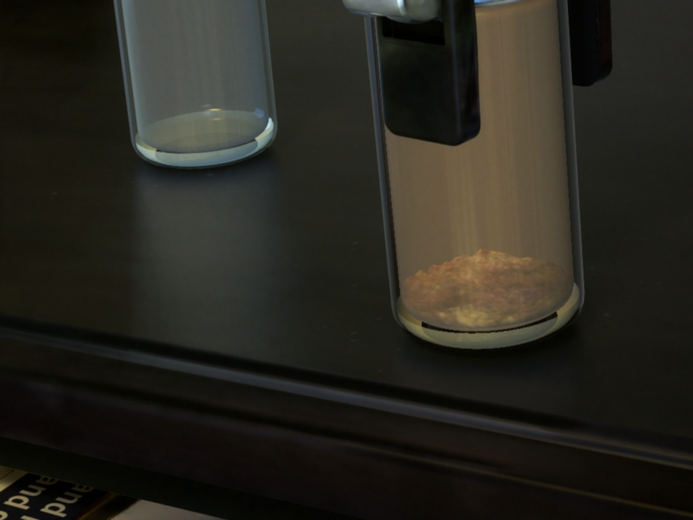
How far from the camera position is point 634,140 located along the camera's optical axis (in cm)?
55.4

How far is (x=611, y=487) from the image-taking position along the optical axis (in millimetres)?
372

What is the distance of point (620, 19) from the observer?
2.231ft

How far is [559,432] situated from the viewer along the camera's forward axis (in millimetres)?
390

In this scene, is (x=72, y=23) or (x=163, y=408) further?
(x=72, y=23)

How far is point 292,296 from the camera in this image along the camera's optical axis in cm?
46.5

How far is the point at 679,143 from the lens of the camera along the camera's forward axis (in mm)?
548

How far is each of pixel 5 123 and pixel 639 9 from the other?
0.230m

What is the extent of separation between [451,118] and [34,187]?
0.668 feet

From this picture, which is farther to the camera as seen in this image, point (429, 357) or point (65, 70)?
point (65, 70)

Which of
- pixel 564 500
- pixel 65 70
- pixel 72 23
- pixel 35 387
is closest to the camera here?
pixel 564 500

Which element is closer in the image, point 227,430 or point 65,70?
point 227,430

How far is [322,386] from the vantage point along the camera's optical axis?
0.419m

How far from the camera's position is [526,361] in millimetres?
419

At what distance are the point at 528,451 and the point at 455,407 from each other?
22mm

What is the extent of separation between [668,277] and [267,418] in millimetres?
107

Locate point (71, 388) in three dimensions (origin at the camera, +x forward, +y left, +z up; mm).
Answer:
(438, 62, -29)

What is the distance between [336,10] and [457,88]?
13.64 inches

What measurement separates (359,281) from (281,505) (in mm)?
63

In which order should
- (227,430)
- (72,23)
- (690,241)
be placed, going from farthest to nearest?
1. (72,23)
2. (690,241)
3. (227,430)

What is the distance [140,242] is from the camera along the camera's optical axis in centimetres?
50.8

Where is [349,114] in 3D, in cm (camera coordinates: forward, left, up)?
(60.0, -0.1, 4.5)

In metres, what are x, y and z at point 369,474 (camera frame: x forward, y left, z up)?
(0.400, -0.005, -0.044)
